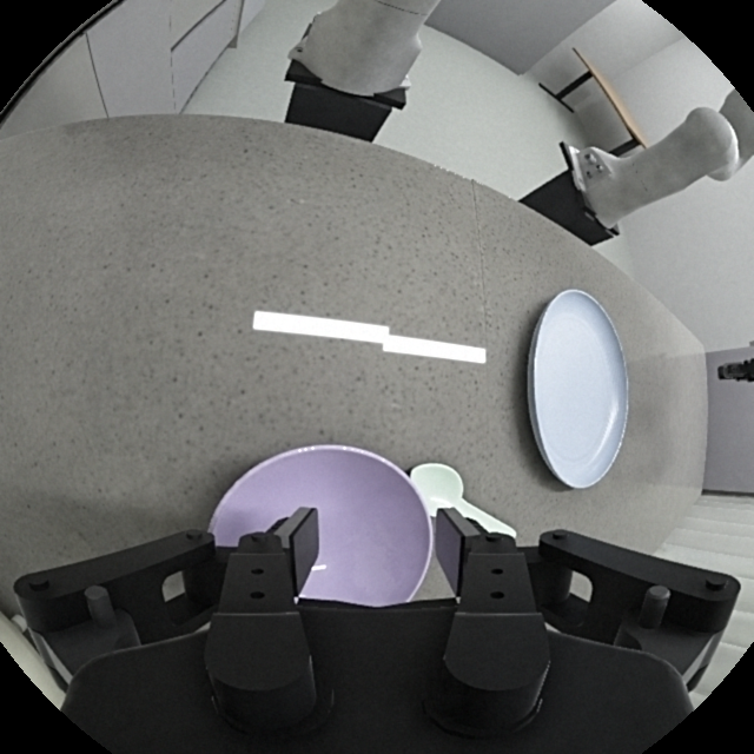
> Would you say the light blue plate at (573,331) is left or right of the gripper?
right
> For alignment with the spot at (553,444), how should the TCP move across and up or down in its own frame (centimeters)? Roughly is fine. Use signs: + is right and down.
[+19, -1]
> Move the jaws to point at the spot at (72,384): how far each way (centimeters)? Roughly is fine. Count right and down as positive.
[-21, -6]
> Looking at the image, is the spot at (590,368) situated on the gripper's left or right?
right
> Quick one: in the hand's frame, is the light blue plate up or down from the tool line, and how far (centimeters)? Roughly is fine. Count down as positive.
-15
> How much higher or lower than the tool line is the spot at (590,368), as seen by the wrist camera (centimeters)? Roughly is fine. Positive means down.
-10
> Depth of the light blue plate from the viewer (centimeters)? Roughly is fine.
34
